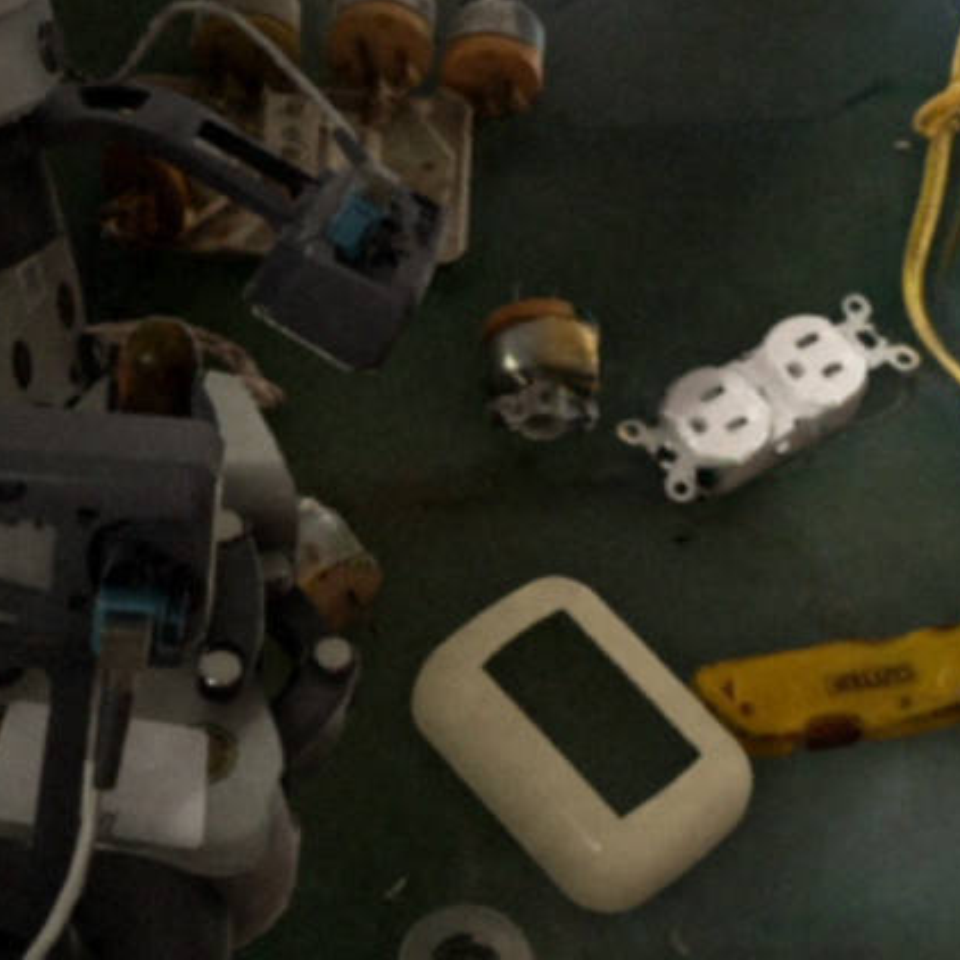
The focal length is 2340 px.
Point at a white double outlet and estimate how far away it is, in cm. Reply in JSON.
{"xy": [772, 392], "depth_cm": 73.7}
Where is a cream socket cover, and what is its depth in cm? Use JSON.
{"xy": [697, 820], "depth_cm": 64.2}
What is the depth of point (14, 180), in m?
0.57
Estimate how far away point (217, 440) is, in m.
0.39
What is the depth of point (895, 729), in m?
0.69
